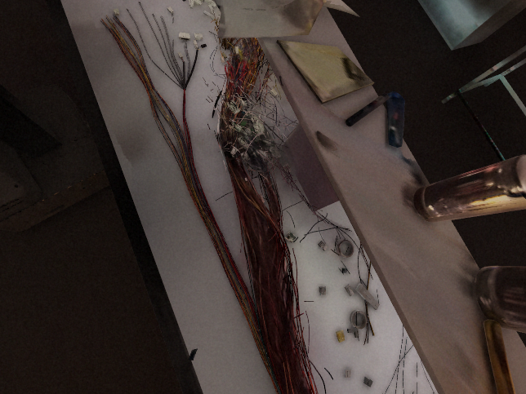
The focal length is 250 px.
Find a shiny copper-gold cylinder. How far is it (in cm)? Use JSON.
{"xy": [519, 176], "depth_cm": 30.3}
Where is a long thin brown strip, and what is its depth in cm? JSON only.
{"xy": [497, 359], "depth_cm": 38.4}
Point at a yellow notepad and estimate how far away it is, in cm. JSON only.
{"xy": [317, 62], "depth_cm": 48.3}
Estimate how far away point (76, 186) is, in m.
1.098
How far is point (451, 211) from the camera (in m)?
0.391
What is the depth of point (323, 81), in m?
0.472
